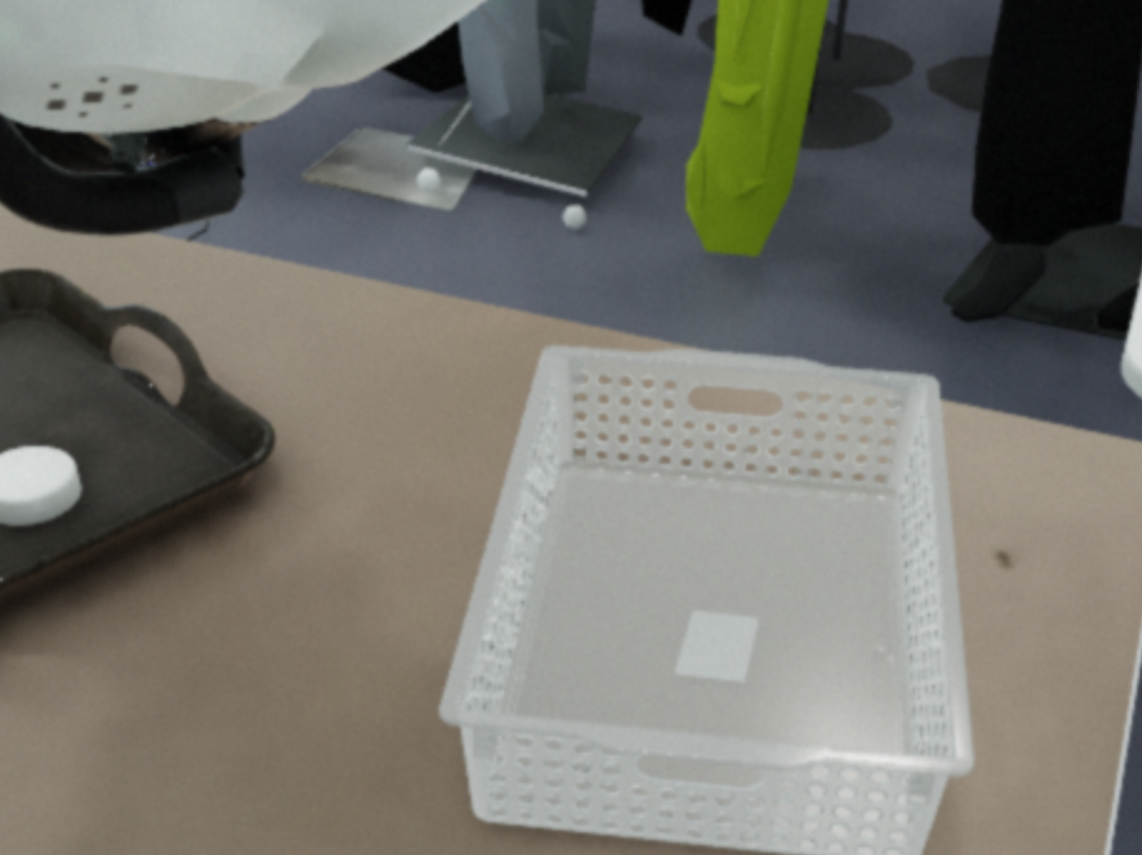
1. Range to the white plastic basket seen at (x=634, y=696)? Report lengths in meters. Round it. Leave out the unit.
0.72
2. How wide is the white plastic basket seen at (x=634, y=696), so I know how far to open the claw? Report lengths in meters. Round it. Leave out the unit.
0.21
